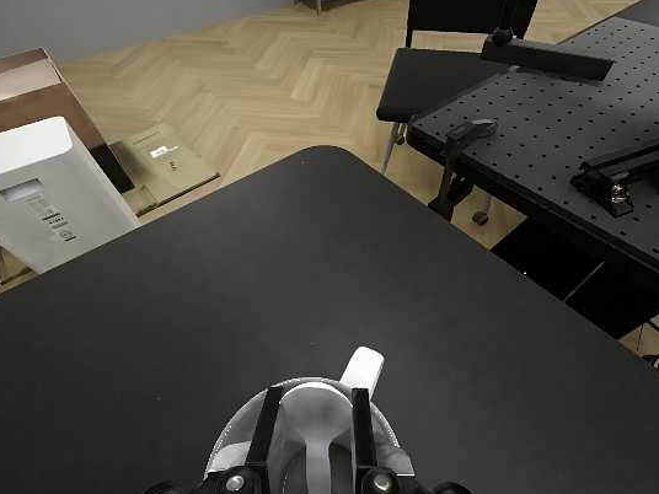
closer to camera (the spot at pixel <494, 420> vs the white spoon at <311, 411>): white spoon at <311, 411>
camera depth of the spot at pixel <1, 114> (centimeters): 120.0
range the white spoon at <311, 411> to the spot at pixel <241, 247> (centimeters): 26.6
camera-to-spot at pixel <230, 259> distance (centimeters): 37.3
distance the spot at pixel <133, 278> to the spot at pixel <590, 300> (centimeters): 58.1
